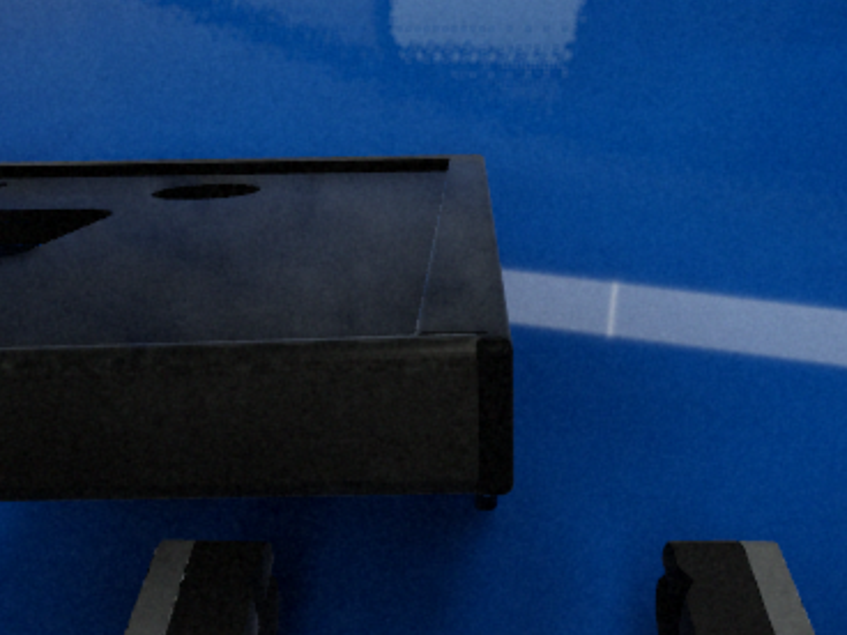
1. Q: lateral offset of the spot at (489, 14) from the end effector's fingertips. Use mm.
right by 11 mm
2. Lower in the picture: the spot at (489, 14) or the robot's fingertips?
the robot's fingertips
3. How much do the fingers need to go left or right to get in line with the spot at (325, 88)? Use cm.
left by 4.5 cm
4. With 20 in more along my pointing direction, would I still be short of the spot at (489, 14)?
no
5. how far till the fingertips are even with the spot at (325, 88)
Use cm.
19.4 cm
